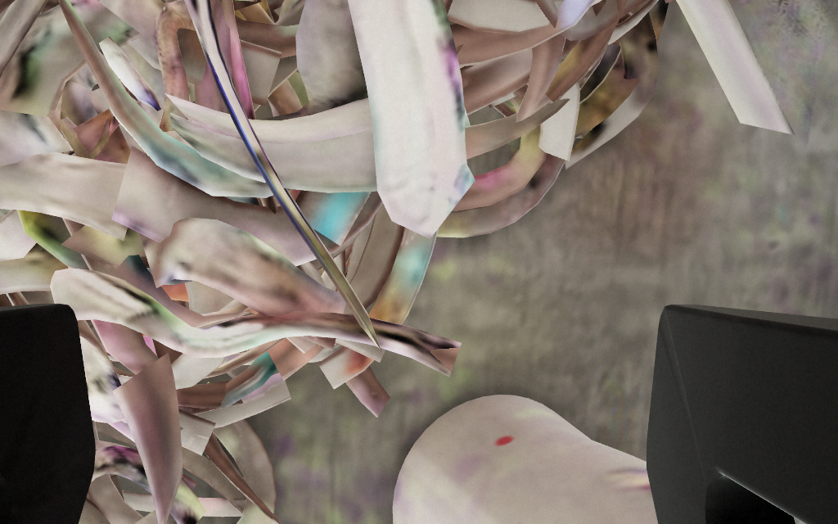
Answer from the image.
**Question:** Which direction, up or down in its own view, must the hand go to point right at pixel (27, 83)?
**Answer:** up

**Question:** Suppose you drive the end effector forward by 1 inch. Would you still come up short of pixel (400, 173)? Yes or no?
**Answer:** yes

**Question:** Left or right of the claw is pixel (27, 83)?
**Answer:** left

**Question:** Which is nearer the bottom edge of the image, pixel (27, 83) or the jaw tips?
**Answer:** the jaw tips

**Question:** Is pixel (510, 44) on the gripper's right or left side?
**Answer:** right

